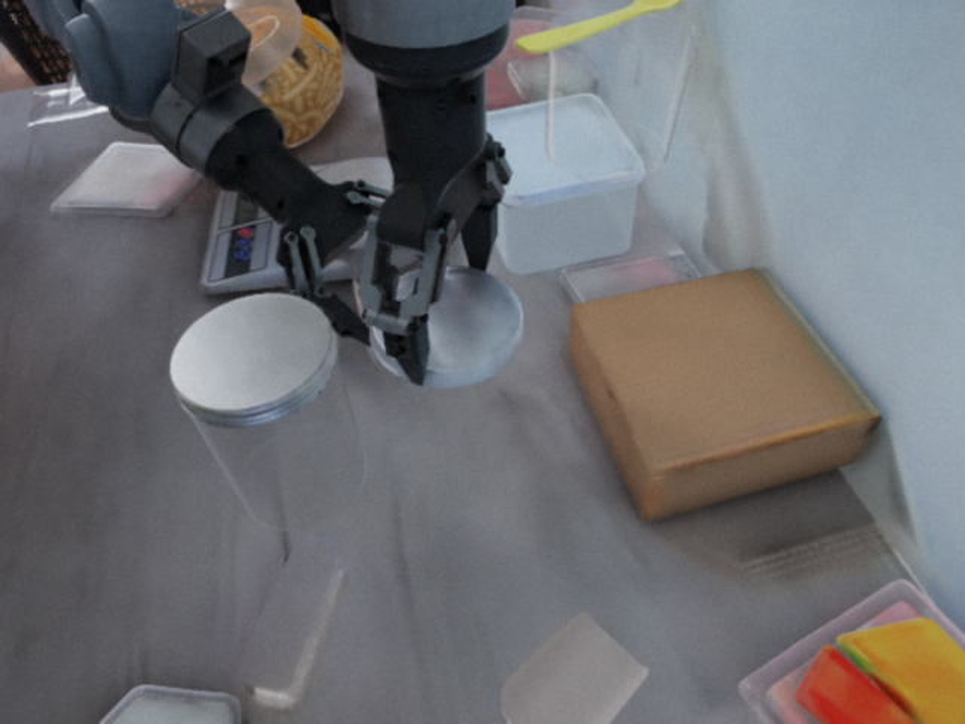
Can you tell whether the brown cardboard box at (673, 392) is broader than 40 centimeters? Return a boolean.

False

